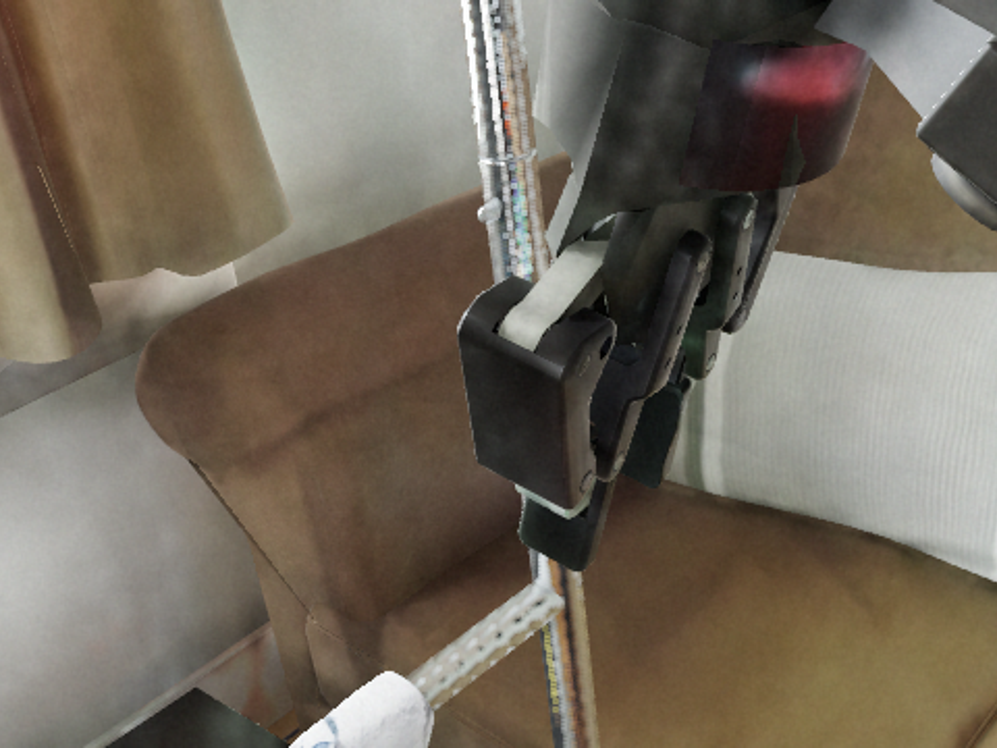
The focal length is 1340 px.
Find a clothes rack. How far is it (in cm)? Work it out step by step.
Position in the image: (514, 185)
Edges: (478, 143), (535, 137)
Size in the image = √((535 - 478)² + (143 - 137)²) = 57 px
True size ≈ 2.4 cm
Depth = focal length × true size / size in the image = 1340 × 2.4 / 57 = 56.4 cm
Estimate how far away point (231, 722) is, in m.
1.216
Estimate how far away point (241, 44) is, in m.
1.579
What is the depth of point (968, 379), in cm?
127.5
